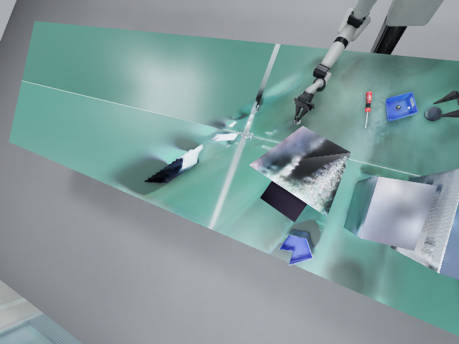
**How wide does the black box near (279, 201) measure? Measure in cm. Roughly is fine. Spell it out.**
nine centimetres

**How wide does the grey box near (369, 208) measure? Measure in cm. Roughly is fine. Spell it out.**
twenty-four centimetres

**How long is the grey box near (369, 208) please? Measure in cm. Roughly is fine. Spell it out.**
thirty-four centimetres

